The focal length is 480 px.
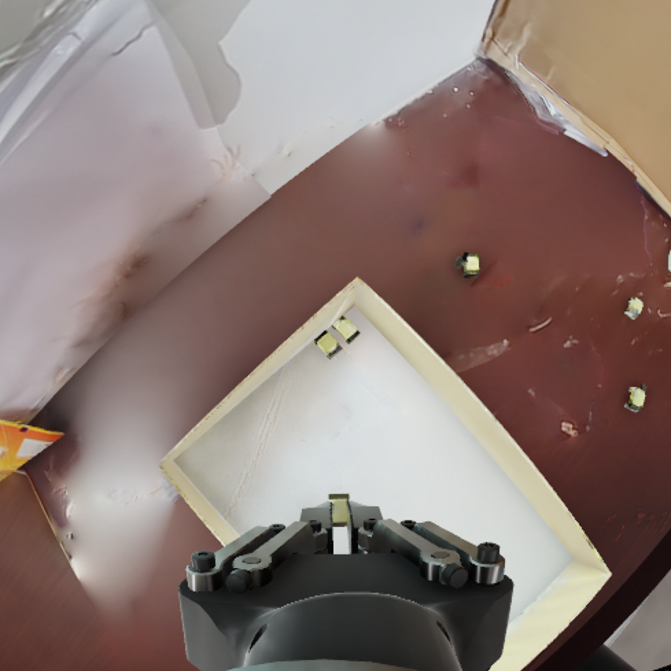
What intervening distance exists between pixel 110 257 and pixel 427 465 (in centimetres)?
23.5

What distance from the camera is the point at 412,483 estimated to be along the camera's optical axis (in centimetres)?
29.8

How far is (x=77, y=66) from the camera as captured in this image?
144mm

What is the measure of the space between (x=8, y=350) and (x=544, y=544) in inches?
14.35

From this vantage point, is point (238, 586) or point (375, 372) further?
point (375, 372)

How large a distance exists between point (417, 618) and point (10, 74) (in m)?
0.203

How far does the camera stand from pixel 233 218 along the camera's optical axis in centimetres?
33.3

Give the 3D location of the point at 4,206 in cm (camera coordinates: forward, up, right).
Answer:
(16.1, 5.9, -13.5)

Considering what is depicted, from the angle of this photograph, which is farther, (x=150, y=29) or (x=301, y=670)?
(x=150, y=29)

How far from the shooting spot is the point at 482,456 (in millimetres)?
302

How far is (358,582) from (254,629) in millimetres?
36

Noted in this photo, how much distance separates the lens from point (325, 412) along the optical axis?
307 millimetres

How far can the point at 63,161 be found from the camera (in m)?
0.172

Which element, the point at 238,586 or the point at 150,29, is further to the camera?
the point at 150,29

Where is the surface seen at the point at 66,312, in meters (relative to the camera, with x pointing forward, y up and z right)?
(0.252, 0.018, -0.158)

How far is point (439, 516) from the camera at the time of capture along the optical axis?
0.293 m

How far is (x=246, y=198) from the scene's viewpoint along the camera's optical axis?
323mm
